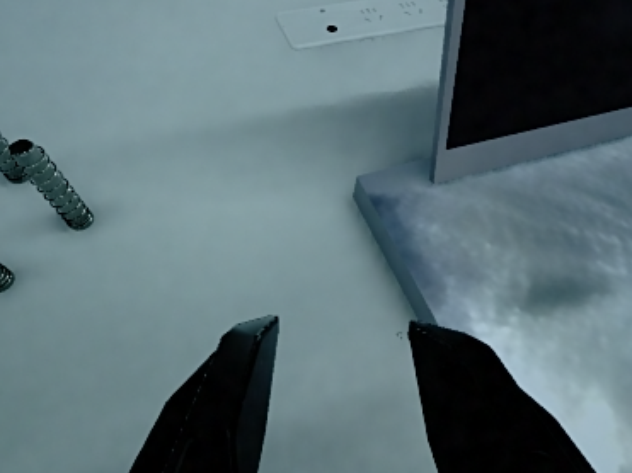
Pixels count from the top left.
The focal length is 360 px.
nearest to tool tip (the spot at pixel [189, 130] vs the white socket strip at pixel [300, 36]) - the spot at pixel [189, 130]
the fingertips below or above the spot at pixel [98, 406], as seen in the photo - above
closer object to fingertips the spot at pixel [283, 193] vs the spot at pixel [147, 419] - the spot at pixel [147, 419]
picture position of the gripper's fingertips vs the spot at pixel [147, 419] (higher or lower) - higher
